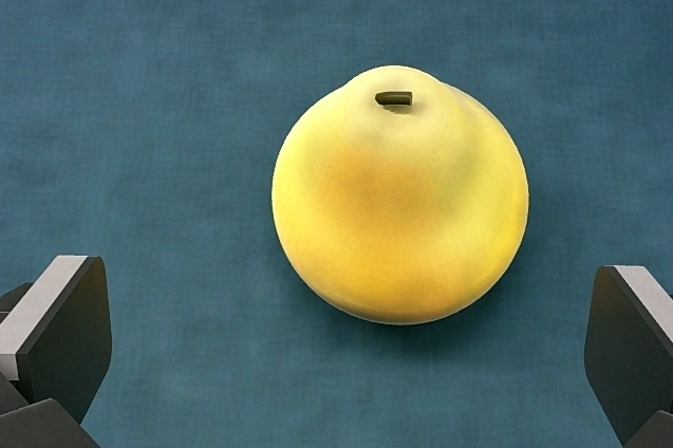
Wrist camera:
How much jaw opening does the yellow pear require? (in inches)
3
